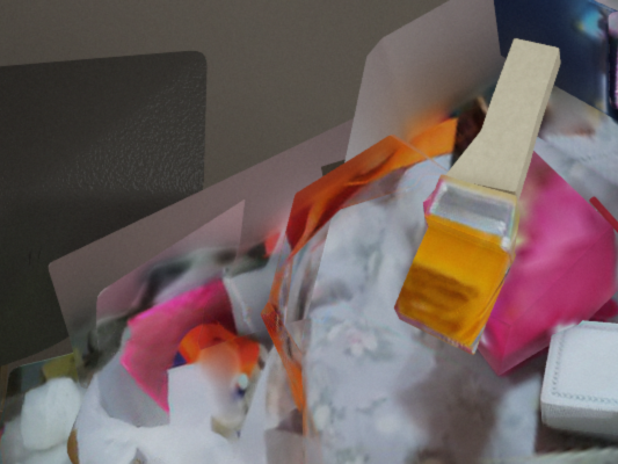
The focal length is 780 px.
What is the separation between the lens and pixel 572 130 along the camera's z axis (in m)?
0.448

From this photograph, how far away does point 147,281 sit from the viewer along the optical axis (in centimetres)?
76.6

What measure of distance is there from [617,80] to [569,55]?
0.080 metres

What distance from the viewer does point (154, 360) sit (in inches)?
29.04

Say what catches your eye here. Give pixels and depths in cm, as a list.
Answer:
- white box (610, 365): 35.9 cm
- orange paint brush (474, 207): 34.1 cm

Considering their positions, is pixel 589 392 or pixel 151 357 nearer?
pixel 589 392

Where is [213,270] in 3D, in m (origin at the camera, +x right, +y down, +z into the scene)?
(-0.092, 0.037, 0.754)

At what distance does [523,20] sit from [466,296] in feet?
0.526

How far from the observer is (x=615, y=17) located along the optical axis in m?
0.343

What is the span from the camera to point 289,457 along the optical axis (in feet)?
2.162

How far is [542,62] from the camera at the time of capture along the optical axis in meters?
0.347

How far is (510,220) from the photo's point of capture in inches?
13.14

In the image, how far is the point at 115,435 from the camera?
0.650m

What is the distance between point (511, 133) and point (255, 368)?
1.347 feet

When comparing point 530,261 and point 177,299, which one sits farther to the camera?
point 177,299

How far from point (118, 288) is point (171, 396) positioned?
0.452 ft

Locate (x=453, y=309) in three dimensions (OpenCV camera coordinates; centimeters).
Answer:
(6.4, 3.4, 34.5)

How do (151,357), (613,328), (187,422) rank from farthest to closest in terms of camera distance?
(151,357)
(187,422)
(613,328)
